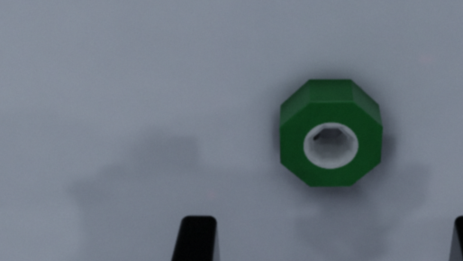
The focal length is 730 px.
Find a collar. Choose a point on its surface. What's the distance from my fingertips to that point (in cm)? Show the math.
Where the fingertips would meet: at (334, 257), depth ≈ 14.8 cm
Collar: at (362, 123), depth ≈ 18.2 cm
Forward = object depth - fingertip depth = 18.2 - 14.8 = 3.4 cm
Right of the fingertips ≈ 0.9 cm
Down from the fingertips ≈ -2.8 cm
Distance = √(forward² + right² + down²) = √(3.4² + 0.9² + (-2.8)²) = 4.5 cm
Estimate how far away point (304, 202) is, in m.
0.211
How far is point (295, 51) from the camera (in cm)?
18.5
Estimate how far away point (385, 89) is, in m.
0.191
